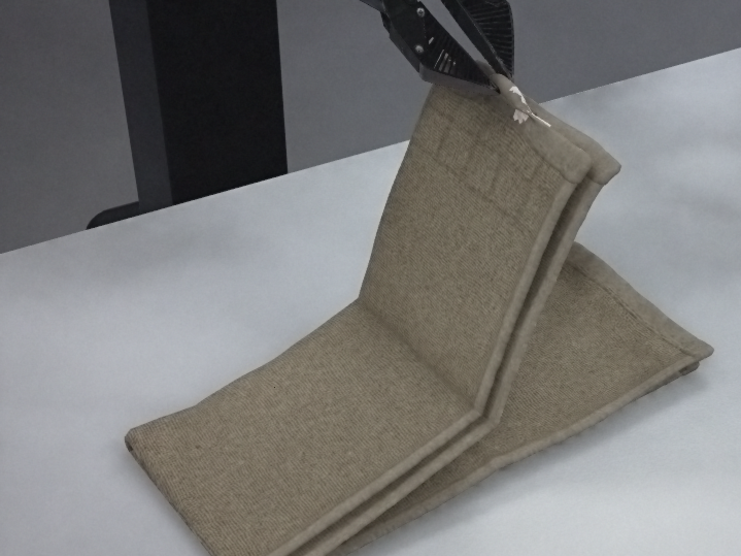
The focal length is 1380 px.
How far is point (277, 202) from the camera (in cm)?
119.6
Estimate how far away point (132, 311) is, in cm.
107.3
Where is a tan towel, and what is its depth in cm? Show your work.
Position in the image: (480, 254)
Opposite edges: (135, 459), (588, 211)
Size in the image = √((588 - 135)² + (459 - 211)²) = 516 px
Actual size ≈ 34.9 cm
Distance from the camera = focal length × actual size / size in the image = 1380 × 34.9 / 516 = 93.3 cm
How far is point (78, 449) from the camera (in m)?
0.956
